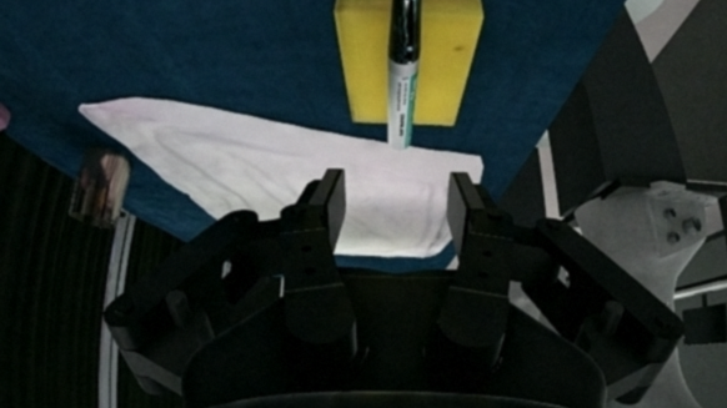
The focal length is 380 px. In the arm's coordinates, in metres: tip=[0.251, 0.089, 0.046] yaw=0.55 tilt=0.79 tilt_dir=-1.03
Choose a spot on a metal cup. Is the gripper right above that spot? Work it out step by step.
Metal cup: at (93, 205)
Where the gripper would land: (400, 66)
Offset right in the picture ≈ -0.315 m
Offset up in the picture ≈ -0.147 m
Picture right, in the arm's axes = (cos(yaw), sin(yaw)) = (cos(0.55), sin(0.55)) = (0.853, 0.523)
Picture up, in the arm's axes = (-sin(yaw), cos(yaw)) = (-0.523, 0.853)
Move = offset right × picture right + offset up × picture up = -0.315 × (0.853, 0.523) + (-0.147) × (-0.523, 0.853) = (-0.192, -0.290) m
Goal = tip + move = (0.251, 0.089) + (-0.192, -0.290) = (0.059, -0.201) m
Length of the move = √((-0.192)² + (-0.290)²) = 0.348 m
Lined up (within 0.02 m)? 0.348 ≥ 0.02, so no
